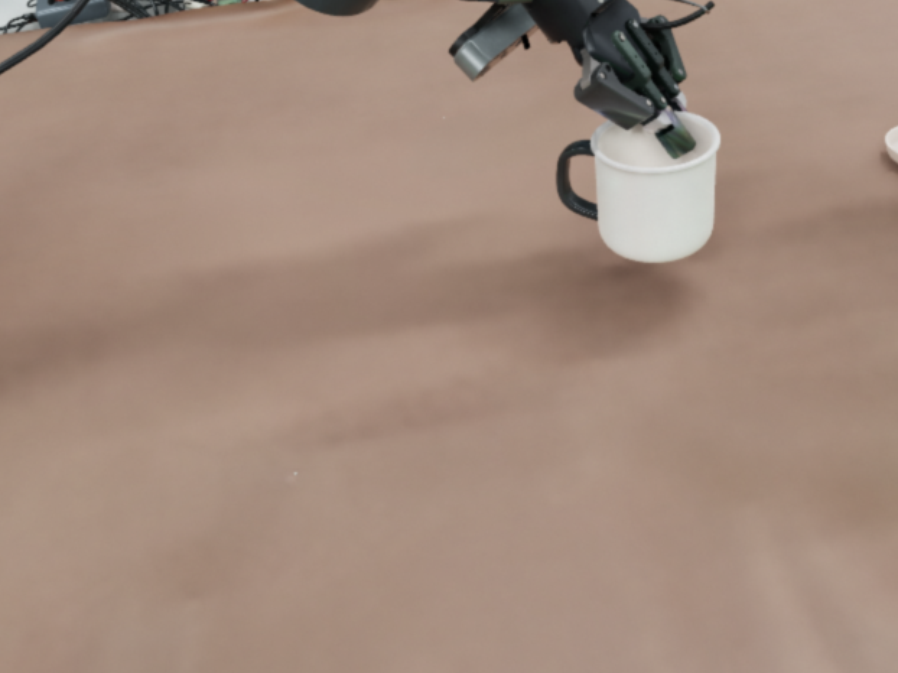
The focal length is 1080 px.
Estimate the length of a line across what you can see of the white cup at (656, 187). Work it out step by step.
Actual span ≈ 12.6 cm
Opposite edges: (557, 187), (714, 187)
Apparent span = 714 − 557 = 157 px
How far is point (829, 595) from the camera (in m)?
0.625
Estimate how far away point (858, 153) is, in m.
1.013
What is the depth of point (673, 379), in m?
0.783
